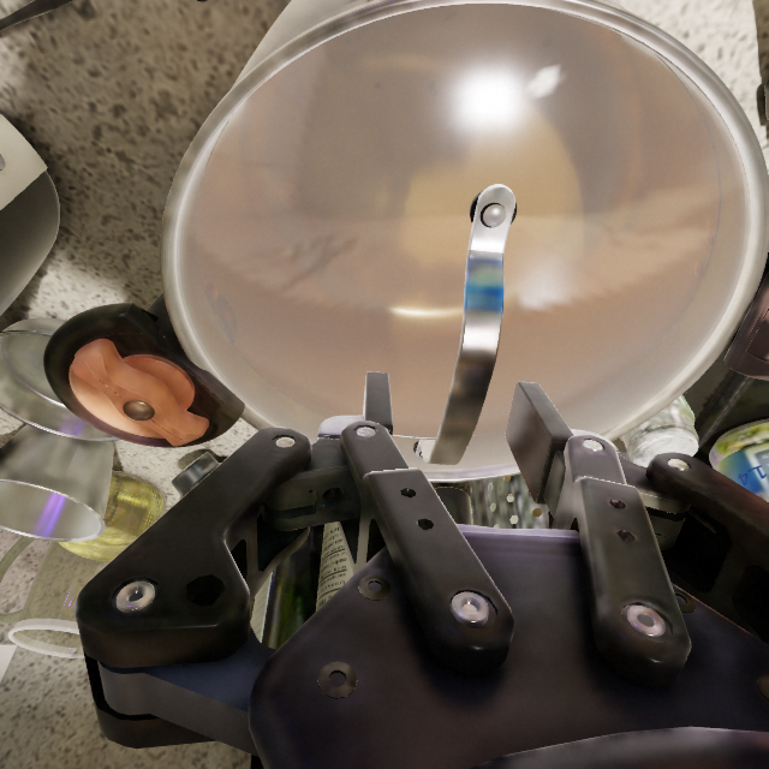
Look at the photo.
### Which way to pixel <758, 460> from the tool tip, left or right?
Right.

### For alignment with the cooking pot at <150, 373>, what lateral step should the arm take?
Left: 12.0 cm.

### What's the along-axis gap between the gripper tips and the cooking pot at <150, 373>?
5.5 cm.

### how far is pixel <108, 63> off the gripper centerline, left or right?
Left: 15.8 cm.

### I need the distance between the fingertips and pixel <120, 160>.
25.9 cm.

### Forward gap along the approach axis between gripper tips and pixel <108, 63>?
16.4 cm.

